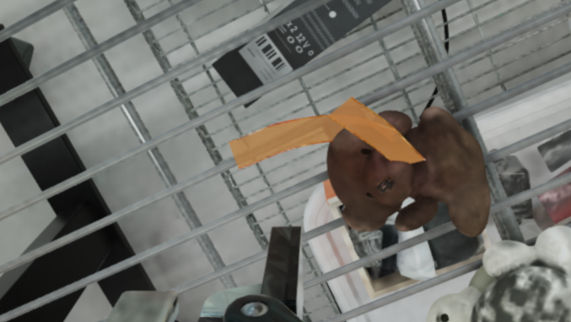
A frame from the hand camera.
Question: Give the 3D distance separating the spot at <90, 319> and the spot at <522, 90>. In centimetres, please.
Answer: 101.6 centimetres

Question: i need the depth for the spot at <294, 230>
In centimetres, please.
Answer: 15.6 centimetres

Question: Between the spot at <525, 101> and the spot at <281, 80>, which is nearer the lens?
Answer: the spot at <281, 80>

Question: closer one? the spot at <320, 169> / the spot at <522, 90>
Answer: the spot at <522, 90>

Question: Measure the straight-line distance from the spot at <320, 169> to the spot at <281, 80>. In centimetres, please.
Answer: 77.1 centimetres

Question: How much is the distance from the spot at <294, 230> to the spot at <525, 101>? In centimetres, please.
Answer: 56.0 centimetres

